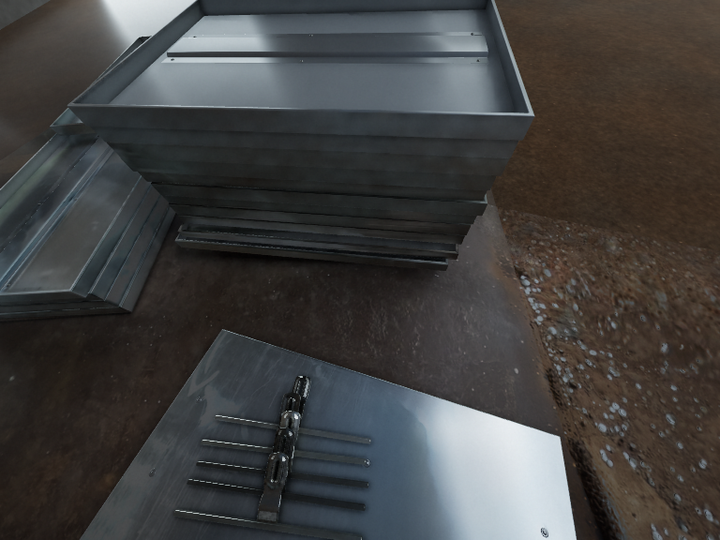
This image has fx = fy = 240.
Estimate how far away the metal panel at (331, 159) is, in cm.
38.1
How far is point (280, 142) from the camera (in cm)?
34.6
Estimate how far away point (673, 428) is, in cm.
40.7
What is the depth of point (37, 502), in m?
0.401
